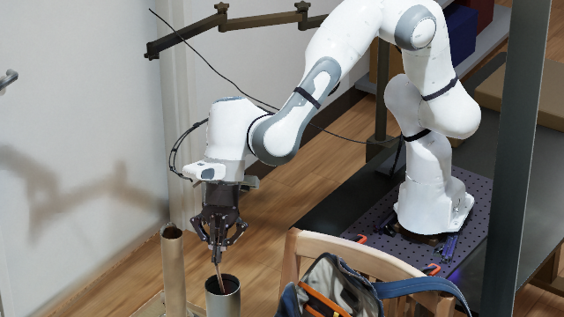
the tall brown cylinder seen at (177, 307) distance to camera: 9 ft
camera depth of the blue bag seen at (348, 295): 10 ft
Distance (the blue bag seen at (348, 295), the spot at pixel (448, 258)): 1 ft
depth at the spot at pixel (450, 261): 10 ft
the spot at pixel (511, 82) depth (from camera): 4 ft
direct distance the spot at pixel (5, 276)–the spot at pixel (450, 261): 5 ft
the spot at pixel (5, 276) depth value: 12 ft
